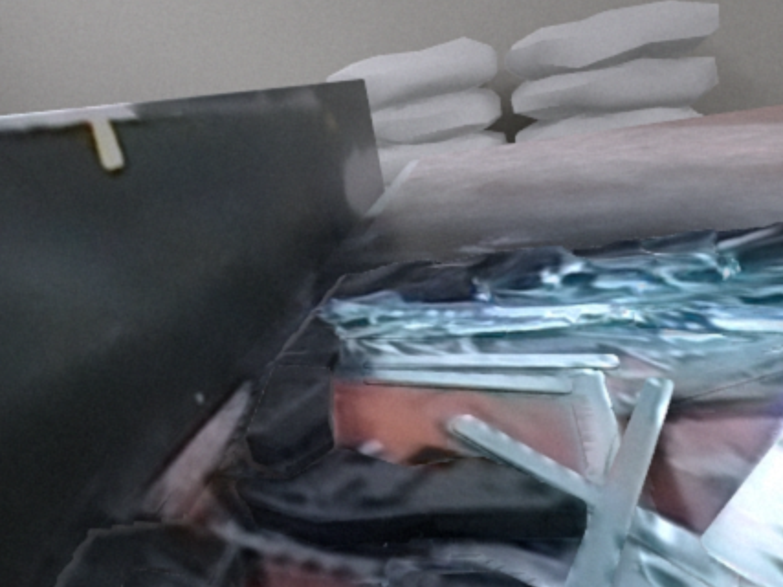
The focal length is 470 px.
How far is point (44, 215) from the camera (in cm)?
17.8
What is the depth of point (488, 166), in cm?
71.2
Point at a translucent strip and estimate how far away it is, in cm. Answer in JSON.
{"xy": [448, 380], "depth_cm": 22.5}
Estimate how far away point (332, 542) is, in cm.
15.3
